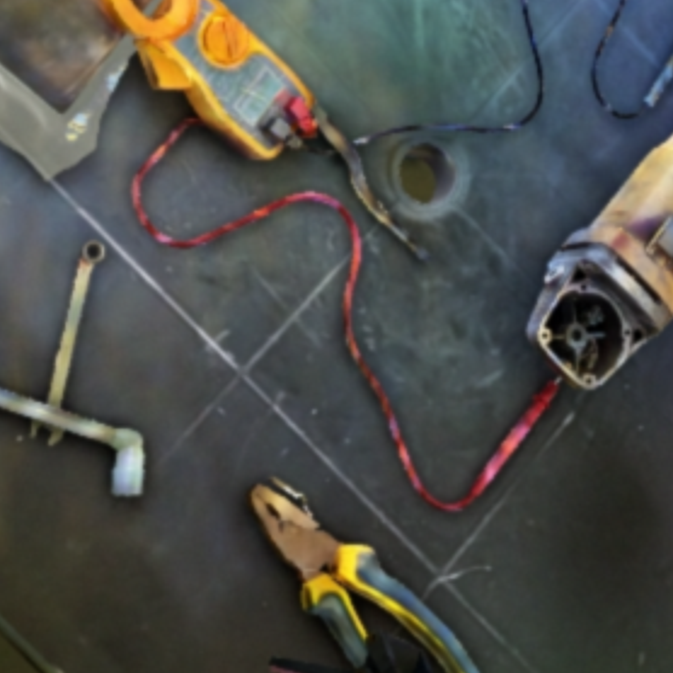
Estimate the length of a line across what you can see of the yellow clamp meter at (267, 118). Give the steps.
Actual size ≈ 6.0 cm
Endpoints: (234, 152), (302, 84)
Size in pixels = √((302 − 234)² + (152 − 84)²) = 96 px
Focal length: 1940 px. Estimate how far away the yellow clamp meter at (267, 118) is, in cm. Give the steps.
Depth = focal length × actual size / size in pixels = 1940 × 6.0 / 96 = 121.2 cm
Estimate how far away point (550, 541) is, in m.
1.248
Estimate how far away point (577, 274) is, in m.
1.240
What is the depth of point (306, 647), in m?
1.178
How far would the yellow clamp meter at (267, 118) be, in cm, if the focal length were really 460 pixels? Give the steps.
Depth = focal length × actual size / size in pixels = 460 × 6.0 / 96 = 28.8 cm
